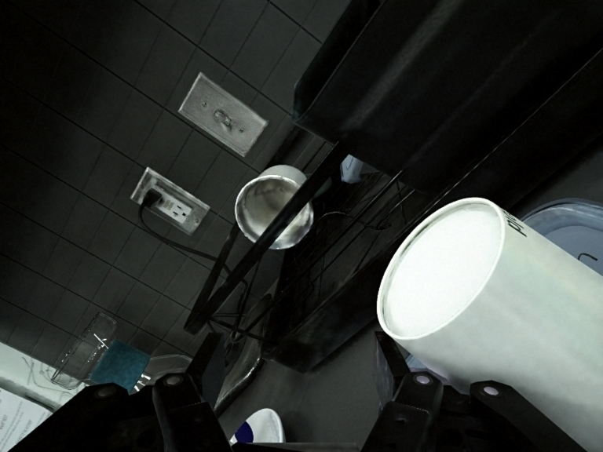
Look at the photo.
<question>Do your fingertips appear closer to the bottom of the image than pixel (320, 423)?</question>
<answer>No.</answer>
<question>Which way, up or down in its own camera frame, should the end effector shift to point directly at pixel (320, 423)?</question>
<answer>Down.</answer>
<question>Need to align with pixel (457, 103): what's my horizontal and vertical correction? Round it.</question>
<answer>Right 3 inches, up 4 inches.</answer>
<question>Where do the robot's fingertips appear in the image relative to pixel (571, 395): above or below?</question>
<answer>Above.</answer>
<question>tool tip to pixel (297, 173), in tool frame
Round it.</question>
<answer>Left 0 inches, up 3 inches, forward 13 inches.</answer>
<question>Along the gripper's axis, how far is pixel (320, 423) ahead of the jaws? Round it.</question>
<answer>5 inches.</answer>
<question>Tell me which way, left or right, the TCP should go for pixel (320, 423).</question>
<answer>Right.</answer>
